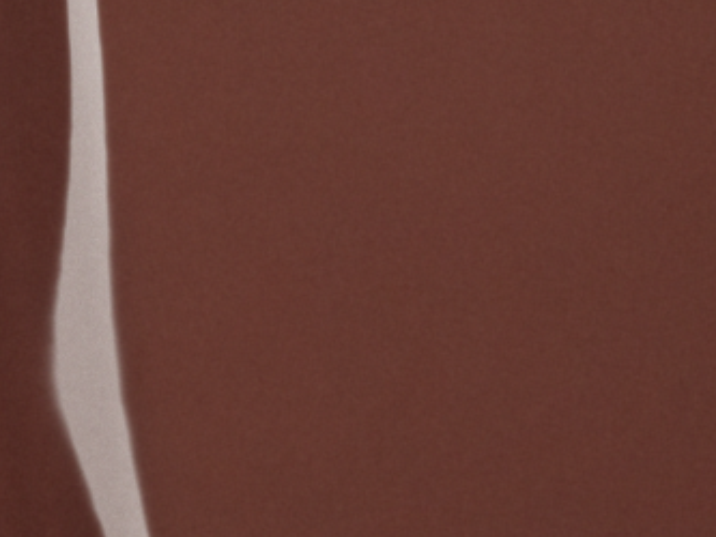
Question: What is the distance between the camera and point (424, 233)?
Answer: The camera is 58.0 centimeters from point (424, 233).

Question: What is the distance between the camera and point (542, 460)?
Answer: The camera is 56.6 centimeters from point (542, 460).

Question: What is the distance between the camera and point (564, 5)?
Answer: The camera is 60.1 centimeters from point (564, 5).

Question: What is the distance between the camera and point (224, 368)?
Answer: The camera is 56.7 centimeters from point (224, 368).

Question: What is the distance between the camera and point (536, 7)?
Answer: The camera is 60.0 centimeters from point (536, 7).

